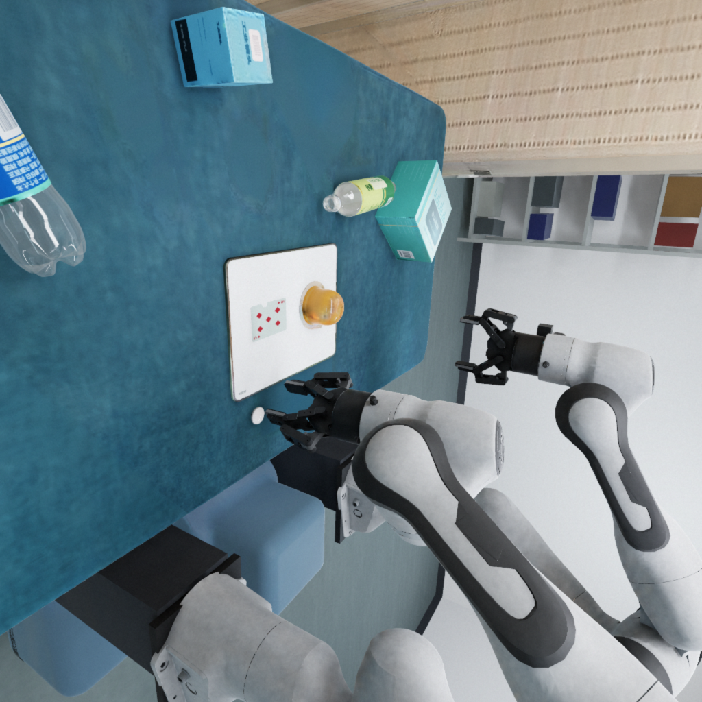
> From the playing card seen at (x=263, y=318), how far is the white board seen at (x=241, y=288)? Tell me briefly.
Estimated: 7.1 centimeters.
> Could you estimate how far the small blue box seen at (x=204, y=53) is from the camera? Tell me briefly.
It's 52.5 centimeters away.
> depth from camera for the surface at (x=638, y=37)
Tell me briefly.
Estimated at 110.8 centimeters.
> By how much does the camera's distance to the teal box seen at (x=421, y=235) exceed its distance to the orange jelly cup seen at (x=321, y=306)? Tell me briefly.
About 20.0 centimeters further away.
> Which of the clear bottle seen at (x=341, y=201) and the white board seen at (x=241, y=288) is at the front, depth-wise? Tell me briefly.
The white board is closer.
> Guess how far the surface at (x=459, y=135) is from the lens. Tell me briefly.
It's 131.4 centimeters away.
